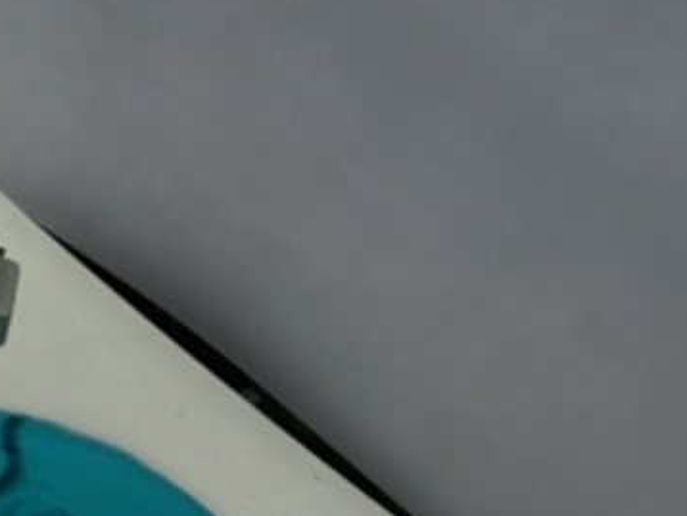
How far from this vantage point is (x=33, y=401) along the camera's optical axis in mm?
467

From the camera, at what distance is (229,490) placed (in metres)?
0.508

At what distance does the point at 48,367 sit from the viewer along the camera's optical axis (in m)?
0.503

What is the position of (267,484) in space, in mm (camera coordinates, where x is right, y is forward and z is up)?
(-61, 535, -191)

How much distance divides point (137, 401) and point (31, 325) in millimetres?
116

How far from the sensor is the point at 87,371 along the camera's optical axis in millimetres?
524

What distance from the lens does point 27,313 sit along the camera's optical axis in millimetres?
536

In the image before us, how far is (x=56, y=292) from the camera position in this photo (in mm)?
577

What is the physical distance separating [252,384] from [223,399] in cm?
9.1

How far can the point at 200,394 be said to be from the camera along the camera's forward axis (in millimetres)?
578

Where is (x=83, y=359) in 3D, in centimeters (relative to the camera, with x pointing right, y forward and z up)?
(-22.1, 53.2, -8.8)

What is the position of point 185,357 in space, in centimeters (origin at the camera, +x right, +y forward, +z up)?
(-14.8, 60.5, -9.4)

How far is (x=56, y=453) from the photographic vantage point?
0.436 meters

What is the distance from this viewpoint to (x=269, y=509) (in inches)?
20.25
